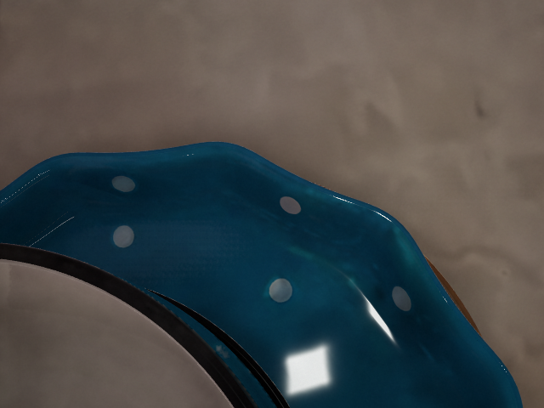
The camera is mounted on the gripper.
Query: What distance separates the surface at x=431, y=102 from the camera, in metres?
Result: The surface at x=431, y=102 sits about 0.23 metres away.
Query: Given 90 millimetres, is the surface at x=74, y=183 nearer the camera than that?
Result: No.
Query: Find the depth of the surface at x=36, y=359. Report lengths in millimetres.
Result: About 141 millimetres.
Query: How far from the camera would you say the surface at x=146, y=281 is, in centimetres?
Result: 19 centimetres or so.
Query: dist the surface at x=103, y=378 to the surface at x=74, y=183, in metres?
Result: That's roughly 0.07 metres.
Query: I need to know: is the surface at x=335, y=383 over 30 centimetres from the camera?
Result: No.
